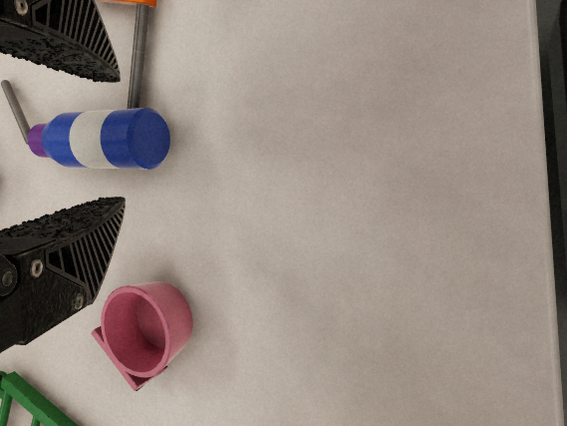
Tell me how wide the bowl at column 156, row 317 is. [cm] That'd be about 4.7 centimeters.
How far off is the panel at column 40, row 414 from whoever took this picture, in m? Estimated at 0.274 meters.
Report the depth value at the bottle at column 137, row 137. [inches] It's 8.0 inches away.
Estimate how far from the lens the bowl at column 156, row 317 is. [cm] Around 23.4 centimeters.
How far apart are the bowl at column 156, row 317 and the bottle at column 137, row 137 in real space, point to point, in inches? It's about 3.7 inches.
